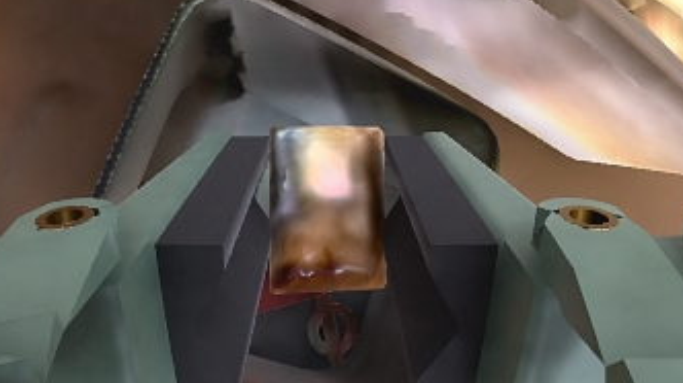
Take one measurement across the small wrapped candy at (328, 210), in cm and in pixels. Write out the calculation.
Actual size ≈ 3.2 cm
Edge pixels: (328, 127), (328, 291)
Size in pixels = 291 - 127 = 164 px
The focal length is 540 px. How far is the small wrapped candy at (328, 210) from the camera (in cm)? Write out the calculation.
Depth = focal length × actual size / size in pixels = 540 × 3.2 / 164 = 10.5 cm
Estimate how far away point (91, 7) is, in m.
0.143
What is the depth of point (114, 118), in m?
0.142
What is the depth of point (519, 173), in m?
0.184
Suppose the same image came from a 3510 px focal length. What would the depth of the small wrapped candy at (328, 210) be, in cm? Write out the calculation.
Depth = focal length × actual size / size in pixels = 3510 × 3.2 / 164 = 68.5 cm
